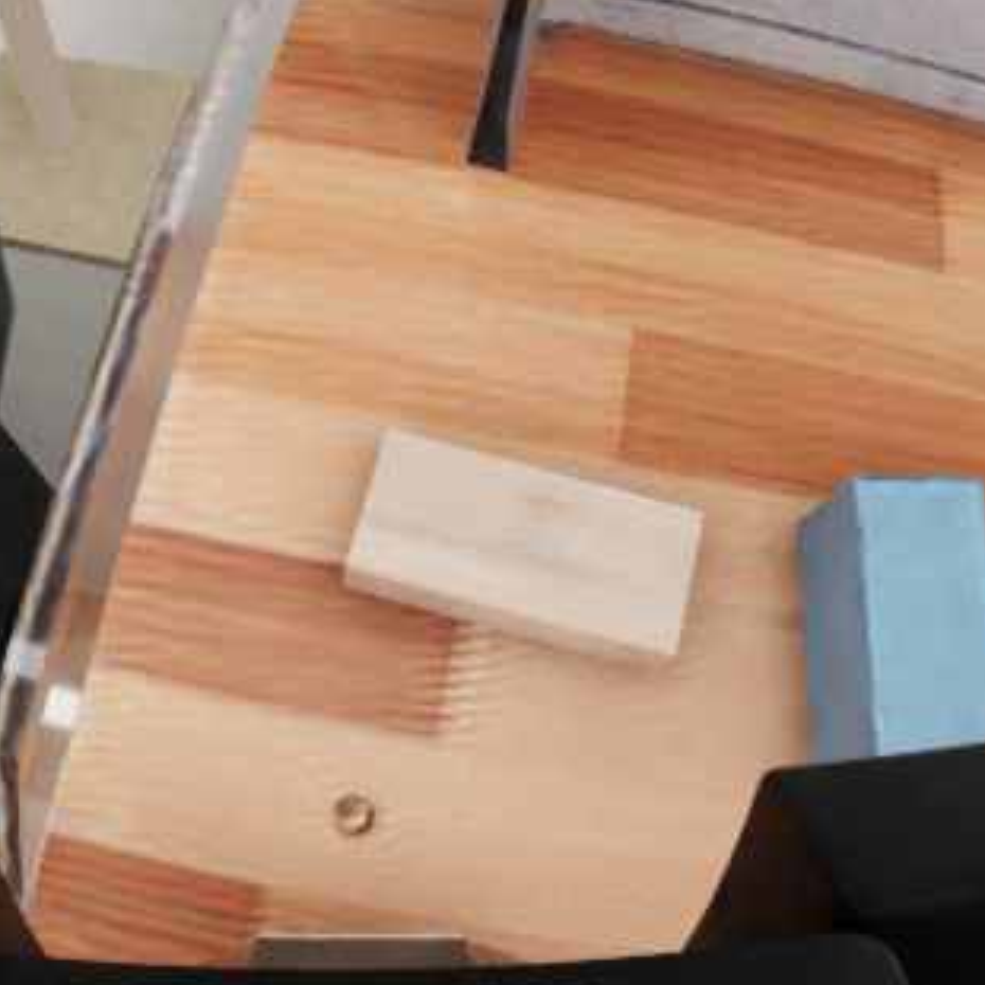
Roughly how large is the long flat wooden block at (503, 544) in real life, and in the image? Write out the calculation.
Actual size: about 6.0 cm
Endpoints: (362, 506), (689, 595)
Apparent size = sqrt((689 - 362)^2 + (595 - 506)^2) = 339 px
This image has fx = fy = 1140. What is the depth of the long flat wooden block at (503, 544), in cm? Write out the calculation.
Distance = focal length * actual size / apparent size = 1140 * 6.0 / 339 = 20.2 cm
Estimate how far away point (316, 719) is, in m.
0.194
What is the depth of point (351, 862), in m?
0.183
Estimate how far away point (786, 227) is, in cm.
24.2
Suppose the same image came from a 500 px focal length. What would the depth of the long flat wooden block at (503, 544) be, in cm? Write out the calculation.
Distance = focal length * actual size / apparent size = 500 * 6.0 / 339 = 8.8 cm
